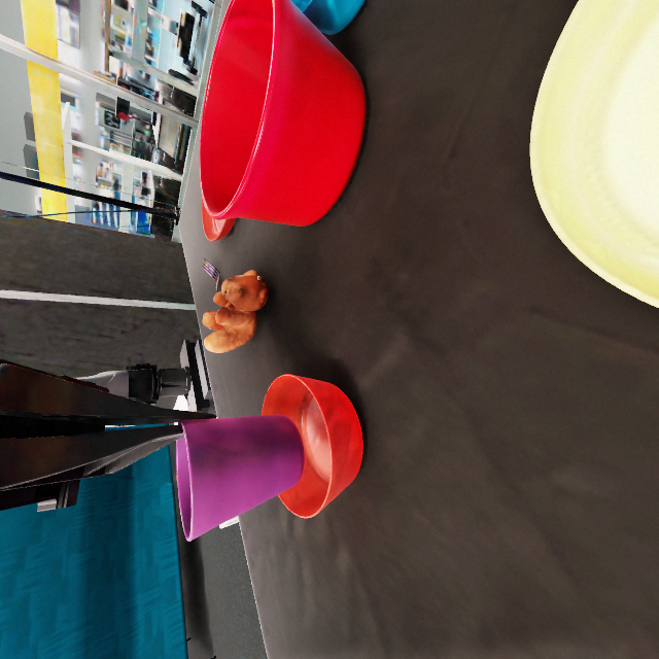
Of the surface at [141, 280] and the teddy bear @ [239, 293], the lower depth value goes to the teddy bear @ [239, 293].
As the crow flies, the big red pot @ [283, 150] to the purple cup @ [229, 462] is 8.6 inches.
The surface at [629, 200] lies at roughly 4.8 inches from the camera.
